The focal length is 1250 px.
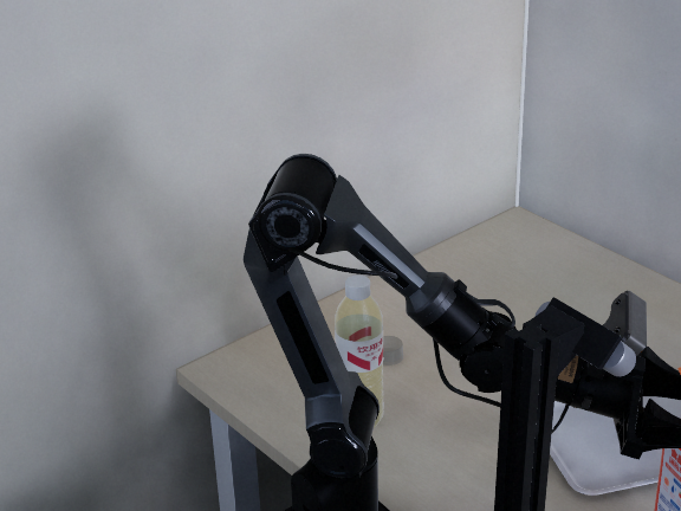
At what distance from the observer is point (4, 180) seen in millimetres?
1458

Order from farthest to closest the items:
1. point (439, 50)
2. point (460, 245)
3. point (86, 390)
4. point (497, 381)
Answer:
1. point (460, 245)
2. point (439, 50)
3. point (86, 390)
4. point (497, 381)

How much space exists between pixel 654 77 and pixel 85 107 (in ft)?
2.695

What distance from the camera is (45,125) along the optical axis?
146.6 centimetres

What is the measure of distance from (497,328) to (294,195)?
25.8cm

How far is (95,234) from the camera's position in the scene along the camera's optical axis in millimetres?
1574

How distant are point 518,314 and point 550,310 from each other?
86.1 cm

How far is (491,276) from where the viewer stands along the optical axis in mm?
1936

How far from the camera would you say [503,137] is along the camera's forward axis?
6.680 feet

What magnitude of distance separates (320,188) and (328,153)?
1.913ft

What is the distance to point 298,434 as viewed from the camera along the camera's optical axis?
5.318 ft

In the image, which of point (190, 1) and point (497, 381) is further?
point (190, 1)

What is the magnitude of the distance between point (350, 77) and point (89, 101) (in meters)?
0.418

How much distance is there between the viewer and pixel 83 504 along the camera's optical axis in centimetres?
174.0

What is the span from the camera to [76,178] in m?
1.522

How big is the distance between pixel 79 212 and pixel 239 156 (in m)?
0.244

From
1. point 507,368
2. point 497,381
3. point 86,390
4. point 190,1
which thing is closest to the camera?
point 507,368

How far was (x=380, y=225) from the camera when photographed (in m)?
1.233

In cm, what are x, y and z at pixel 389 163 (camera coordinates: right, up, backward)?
(7.4, 13.8, -188.2)

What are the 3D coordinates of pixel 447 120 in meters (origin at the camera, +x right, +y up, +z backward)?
(0.165, 0.209, -1.930)

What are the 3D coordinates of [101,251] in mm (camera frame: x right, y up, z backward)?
(-305, 5, -1590)

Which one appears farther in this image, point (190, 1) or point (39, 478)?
point (39, 478)

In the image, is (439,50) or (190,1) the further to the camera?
(439,50)
